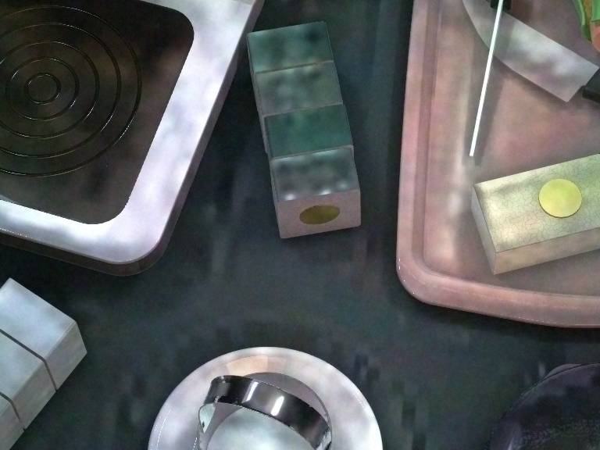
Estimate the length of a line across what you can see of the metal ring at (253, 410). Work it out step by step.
Real size ≈ 5.5 cm
Edge pixels: (198, 410), (327, 410)
Size in pixels = 327 - 198 = 129 px
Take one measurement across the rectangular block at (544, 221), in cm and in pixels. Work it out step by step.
Real size ≈ 4.1 cm
Edge pixels: (532, 170), (554, 259)
Size in pixels = sqrt((554 - 532)^2 + (259 - 170)^2) = 92 px
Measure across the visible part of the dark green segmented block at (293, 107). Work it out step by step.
Real size ≈ 3.8 cm
Edge pixels: (258, 114), (342, 98)
Size in pixels = sqrt((342 - 258)^2 + (114 - 98)^2) = 86 px
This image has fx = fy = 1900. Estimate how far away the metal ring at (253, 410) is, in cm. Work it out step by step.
Distance = focal length * real size / size in pixels = 1900 * 5.5 / 129 = 81.0 cm
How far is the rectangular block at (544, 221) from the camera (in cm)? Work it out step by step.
Distance = focal length * real size / size in pixels = 1900 * 4.1 / 92 = 84.7 cm
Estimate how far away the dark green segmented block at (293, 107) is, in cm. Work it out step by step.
Distance = focal length * real size / size in pixels = 1900 * 3.8 / 86 = 84.0 cm
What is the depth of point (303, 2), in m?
0.911
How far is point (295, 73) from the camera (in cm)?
85.1
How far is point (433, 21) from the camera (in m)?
0.896
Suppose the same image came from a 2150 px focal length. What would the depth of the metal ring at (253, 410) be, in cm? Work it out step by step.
Distance = focal length * real size / size in pixels = 2150 * 5.5 / 129 = 91.7 cm
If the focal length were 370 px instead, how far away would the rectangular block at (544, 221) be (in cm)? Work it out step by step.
Distance = focal length * real size / size in pixels = 370 * 4.1 / 92 = 16.5 cm
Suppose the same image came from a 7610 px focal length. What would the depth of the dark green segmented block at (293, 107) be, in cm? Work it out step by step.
Distance = focal length * real size / size in pixels = 7610 * 3.8 / 86 = 336.3 cm
